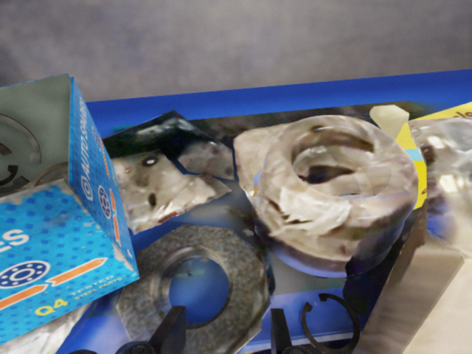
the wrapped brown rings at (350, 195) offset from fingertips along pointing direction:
13.2 cm
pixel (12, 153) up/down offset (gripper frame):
up 10.0 cm
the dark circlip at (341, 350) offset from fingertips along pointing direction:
6.9 cm
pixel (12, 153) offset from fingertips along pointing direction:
7.0 cm
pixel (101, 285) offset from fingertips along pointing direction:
3.0 cm
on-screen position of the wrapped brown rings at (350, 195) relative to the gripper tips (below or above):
above
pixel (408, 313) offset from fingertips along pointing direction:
2.2 cm
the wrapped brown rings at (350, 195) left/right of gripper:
right
